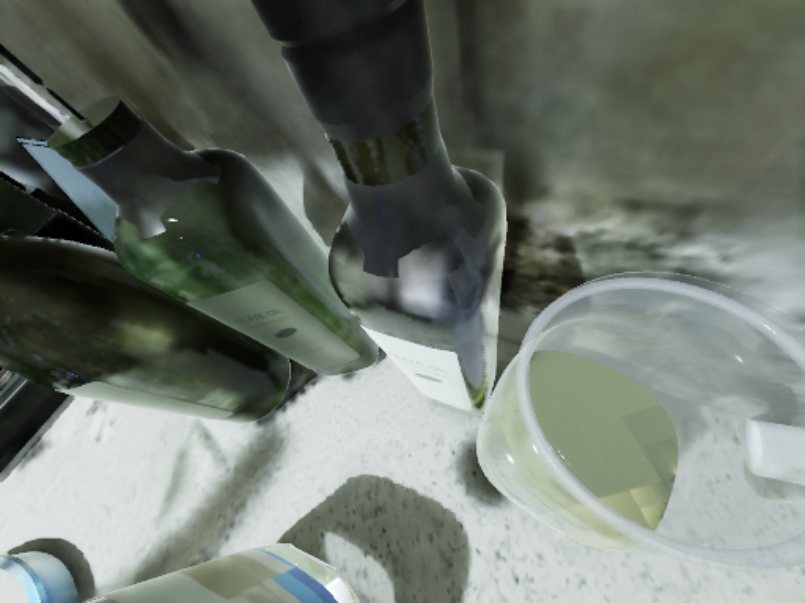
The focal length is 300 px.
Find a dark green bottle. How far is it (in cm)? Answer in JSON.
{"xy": [225, 214], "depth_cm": 13.1}
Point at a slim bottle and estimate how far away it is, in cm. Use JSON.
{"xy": [345, 69], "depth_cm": 4.6}
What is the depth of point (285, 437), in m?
0.283
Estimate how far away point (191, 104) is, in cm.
18.2
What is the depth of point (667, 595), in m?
0.177
